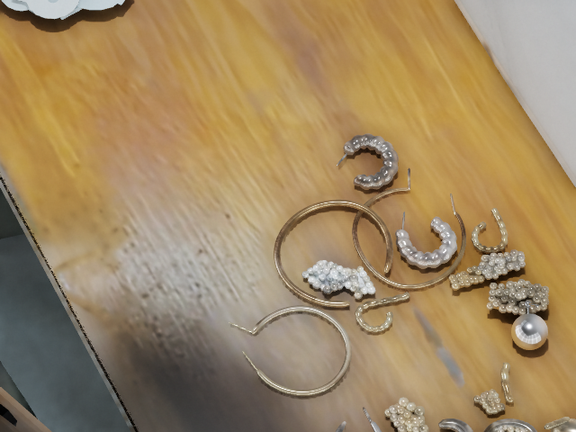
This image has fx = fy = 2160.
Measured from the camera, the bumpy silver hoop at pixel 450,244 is 102.6 centimeters away.
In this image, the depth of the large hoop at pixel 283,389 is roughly 98.7 centimeters.
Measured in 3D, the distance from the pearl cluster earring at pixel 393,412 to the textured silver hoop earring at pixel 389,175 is 12.8 centimeters.
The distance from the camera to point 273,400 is 98.8 centimeters.
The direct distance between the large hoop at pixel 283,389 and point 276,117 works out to 15.3 centimeters.
